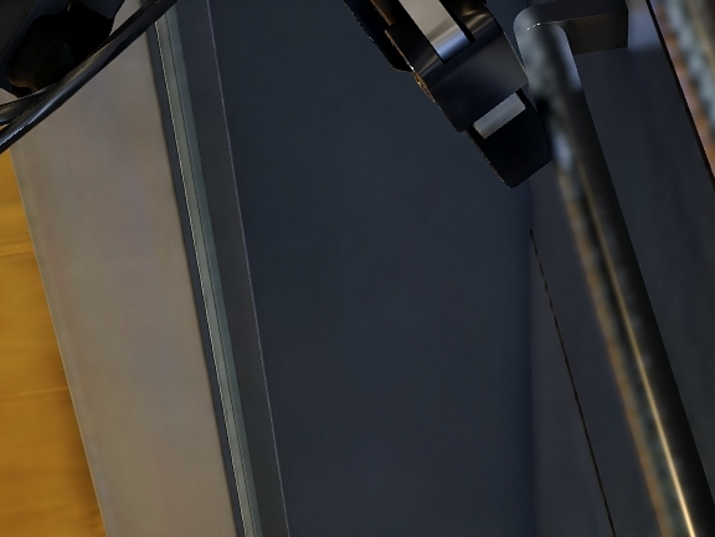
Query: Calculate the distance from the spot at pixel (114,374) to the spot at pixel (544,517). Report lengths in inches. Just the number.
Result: 9.3
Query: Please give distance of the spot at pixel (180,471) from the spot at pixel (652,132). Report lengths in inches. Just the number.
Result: 21.2
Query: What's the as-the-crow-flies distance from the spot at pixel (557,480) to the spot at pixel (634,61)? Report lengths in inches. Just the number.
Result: 15.8
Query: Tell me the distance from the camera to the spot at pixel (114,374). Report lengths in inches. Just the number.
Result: 44.5
